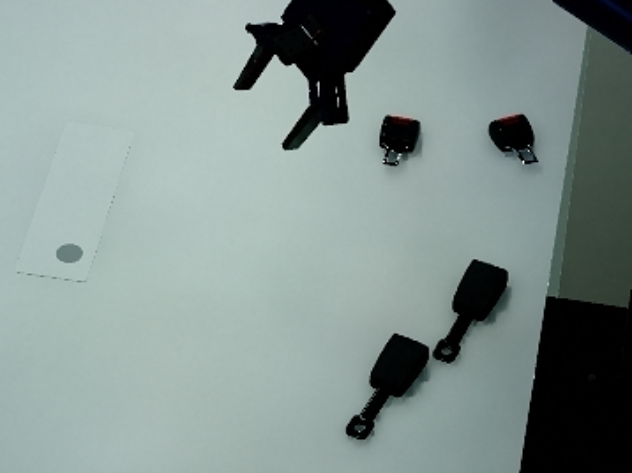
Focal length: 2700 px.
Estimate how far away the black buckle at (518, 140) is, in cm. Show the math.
Real size ≈ 5.3 cm
Edges: (496, 146), (534, 136)
Apparent size = sqrt((534 - 496)^2 + (146 - 136)^2) = 39 px
Distance from the camera = focal length * real size / apparent size = 2700 * 5.3 / 39 = 366.9 cm
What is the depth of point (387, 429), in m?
3.284
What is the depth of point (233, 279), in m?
3.468
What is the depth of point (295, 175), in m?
3.606
